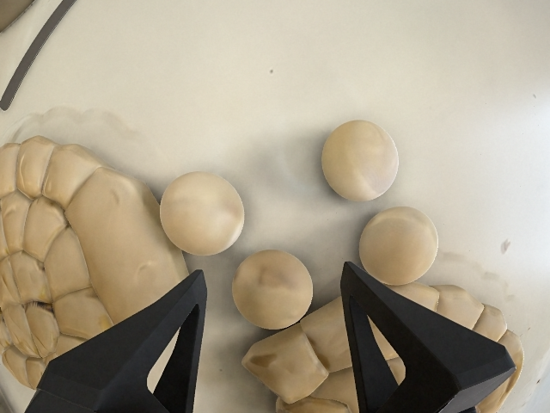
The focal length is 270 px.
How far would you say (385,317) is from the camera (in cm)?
6.8

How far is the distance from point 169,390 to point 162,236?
0.10 metres

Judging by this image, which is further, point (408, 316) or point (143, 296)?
point (143, 296)

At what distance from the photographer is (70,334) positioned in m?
0.14

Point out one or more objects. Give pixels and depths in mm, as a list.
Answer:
- grey blade (22, 69): 177 mm
- dough portion (88, 313): 144 mm

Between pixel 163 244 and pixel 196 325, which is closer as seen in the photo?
pixel 196 325

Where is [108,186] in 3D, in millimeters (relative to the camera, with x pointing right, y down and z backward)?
(-106, -13, -150)

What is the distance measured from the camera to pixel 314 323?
16.0 cm

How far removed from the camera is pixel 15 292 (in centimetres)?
14.3

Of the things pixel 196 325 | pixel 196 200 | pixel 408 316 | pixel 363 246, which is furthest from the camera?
pixel 363 246

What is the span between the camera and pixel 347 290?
10.3 cm

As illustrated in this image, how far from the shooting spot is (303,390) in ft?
0.49

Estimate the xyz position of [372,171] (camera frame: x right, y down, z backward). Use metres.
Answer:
(0.055, -0.020, -0.147)

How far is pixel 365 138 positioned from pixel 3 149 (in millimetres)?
292

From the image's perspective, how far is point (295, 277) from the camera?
0.15 m

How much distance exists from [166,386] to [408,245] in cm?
14.1

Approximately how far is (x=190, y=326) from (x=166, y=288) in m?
0.07

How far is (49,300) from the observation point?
0.476ft
